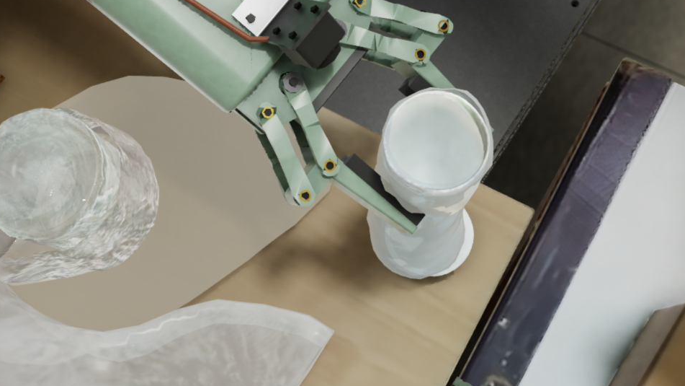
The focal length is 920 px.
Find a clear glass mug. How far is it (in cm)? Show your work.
Pixel: (54, 174)
Opposite edges: (27, 243), (67, 113)
Apparent span = √((67 − 27)² + (243 − 113)²) = 136 px
Physical span ≈ 8.9 cm
Depth = focal length × physical span / apparent span = 920 × 8.9 / 136 = 60.2 cm
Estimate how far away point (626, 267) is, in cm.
62.6
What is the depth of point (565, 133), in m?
1.49
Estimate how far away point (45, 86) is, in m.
0.73
